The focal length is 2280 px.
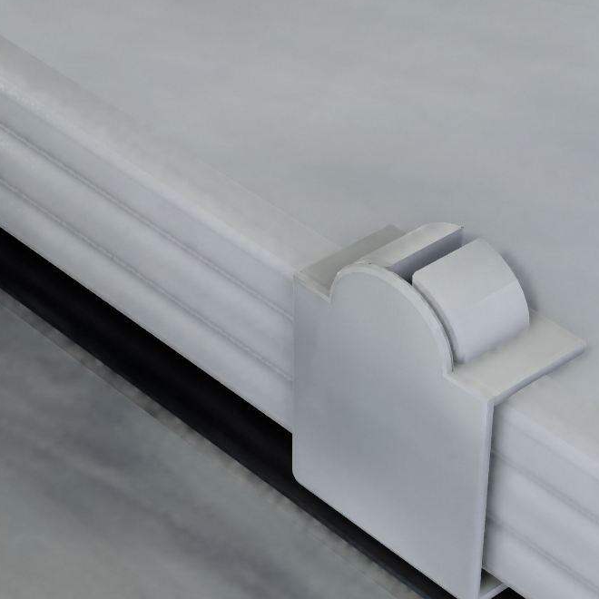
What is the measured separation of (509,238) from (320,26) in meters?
0.11

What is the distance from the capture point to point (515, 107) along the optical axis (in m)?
0.57

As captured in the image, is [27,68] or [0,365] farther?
[0,365]

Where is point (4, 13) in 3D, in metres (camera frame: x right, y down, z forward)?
(-0.078, -0.076, 0.607)

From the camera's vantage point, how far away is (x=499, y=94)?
22.62 inches

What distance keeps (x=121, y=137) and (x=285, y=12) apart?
7.5 centimetres

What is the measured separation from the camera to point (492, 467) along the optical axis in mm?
488

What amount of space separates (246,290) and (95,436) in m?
0.88

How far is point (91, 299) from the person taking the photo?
1504mm

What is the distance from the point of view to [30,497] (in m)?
1.35

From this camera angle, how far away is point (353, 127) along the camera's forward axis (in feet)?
1.84

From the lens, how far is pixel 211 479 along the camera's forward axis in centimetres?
136.7

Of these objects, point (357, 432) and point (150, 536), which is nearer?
point (357, 432)

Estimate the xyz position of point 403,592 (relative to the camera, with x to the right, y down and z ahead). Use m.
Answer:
(0.059, 0.166, 1.290)

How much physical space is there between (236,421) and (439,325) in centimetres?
95.7

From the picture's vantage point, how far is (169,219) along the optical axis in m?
0.55

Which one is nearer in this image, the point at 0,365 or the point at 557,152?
the point at 557,152
